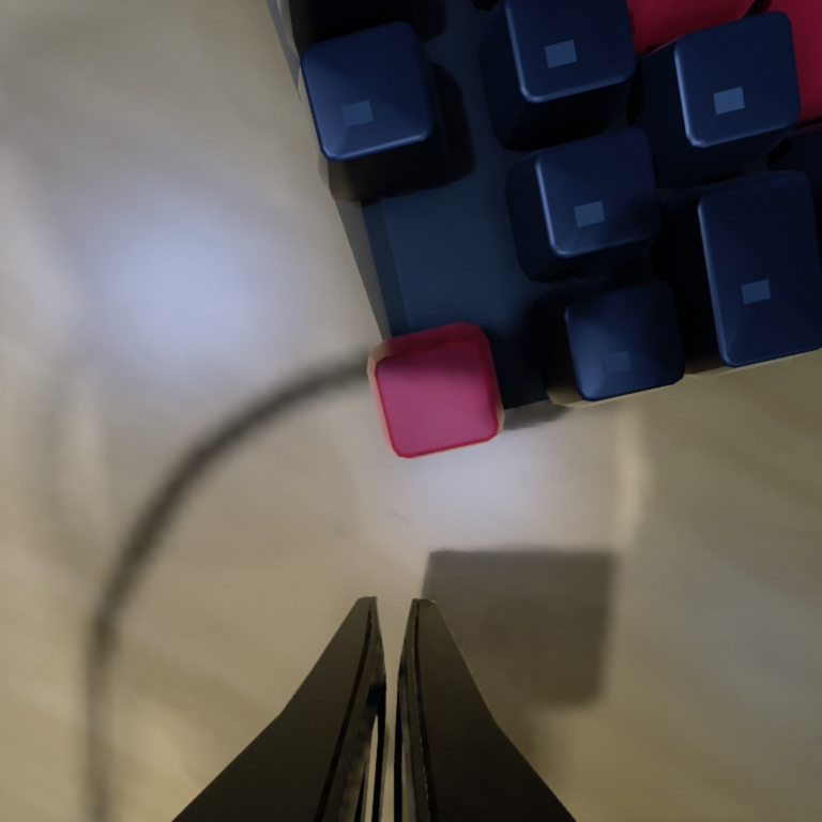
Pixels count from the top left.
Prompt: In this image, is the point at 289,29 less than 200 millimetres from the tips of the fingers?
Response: Yes

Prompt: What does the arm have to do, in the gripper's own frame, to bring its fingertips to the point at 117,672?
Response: Left: 64 millimetres / down: 34 millimetres / forward: 21 millimetres

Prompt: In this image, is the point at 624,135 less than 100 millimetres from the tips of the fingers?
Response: Yes

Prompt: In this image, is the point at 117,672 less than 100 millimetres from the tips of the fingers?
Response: Yes

